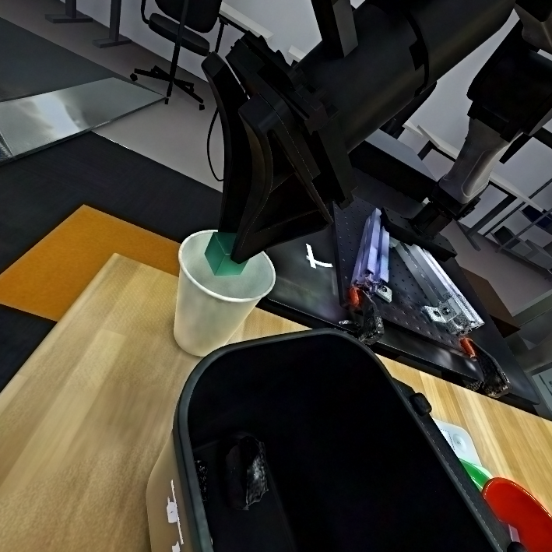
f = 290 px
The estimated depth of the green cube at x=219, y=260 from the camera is 22.4 centimeters.
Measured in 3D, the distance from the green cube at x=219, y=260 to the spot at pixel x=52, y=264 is 116.3 centimeters.
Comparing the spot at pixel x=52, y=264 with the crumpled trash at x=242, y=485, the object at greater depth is the spot at pixel x=52, y=264.
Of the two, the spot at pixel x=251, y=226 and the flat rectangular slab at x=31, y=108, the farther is the flat rectangular slab at x=31, y=108.
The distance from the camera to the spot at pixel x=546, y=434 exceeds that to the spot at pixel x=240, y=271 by 25.9 centimeters.
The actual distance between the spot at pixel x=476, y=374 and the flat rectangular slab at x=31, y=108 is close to 216.3 centimeters.
